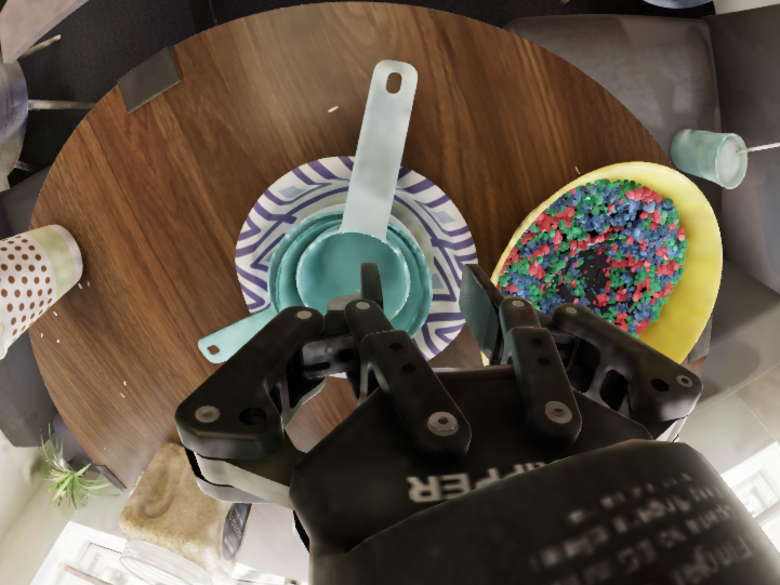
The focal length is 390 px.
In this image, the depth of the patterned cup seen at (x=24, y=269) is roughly 212 millimetres.
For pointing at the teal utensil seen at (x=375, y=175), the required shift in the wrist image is up.
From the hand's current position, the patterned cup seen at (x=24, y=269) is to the left.
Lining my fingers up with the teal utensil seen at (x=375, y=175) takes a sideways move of 17 millimetres to the left.
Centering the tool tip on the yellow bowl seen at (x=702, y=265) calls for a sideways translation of 204 millimetres to the right.
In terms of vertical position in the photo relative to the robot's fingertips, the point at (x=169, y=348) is further down.
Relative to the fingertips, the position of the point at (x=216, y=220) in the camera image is higher.
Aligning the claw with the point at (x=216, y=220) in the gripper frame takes 125 millimetres to the left and 3 millimetres up.
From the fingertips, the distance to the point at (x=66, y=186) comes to 300 millimetres.
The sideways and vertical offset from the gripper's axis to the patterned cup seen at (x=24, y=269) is 274 millimetres to the left and 14 millimetres down.
